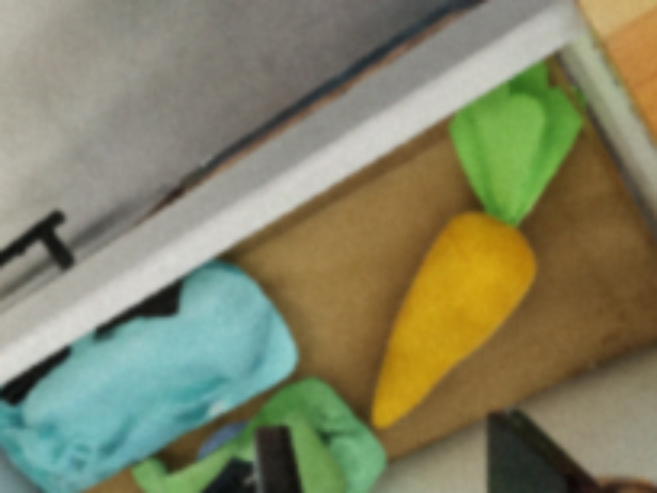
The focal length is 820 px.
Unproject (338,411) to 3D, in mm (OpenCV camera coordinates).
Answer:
(3, 76, 380)

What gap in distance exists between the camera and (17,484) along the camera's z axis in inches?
15.71

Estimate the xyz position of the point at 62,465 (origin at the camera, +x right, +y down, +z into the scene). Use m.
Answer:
(-0.127, 0.104, 0.373)

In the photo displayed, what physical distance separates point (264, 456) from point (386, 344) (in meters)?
0.230

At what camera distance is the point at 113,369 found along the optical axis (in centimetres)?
35.0

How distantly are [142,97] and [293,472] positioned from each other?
2.463ft

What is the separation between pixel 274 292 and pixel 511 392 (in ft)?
0.398

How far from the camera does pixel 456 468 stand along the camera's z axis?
37.8cm

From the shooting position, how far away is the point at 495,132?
1.069ft

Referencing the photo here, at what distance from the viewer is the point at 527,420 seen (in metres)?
0.160

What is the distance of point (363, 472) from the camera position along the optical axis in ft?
1.282

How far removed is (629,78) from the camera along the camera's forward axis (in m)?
0.247

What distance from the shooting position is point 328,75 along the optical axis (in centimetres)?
81.8

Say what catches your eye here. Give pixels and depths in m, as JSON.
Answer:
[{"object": "carrot plushie", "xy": [443, 312], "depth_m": 0.330}]
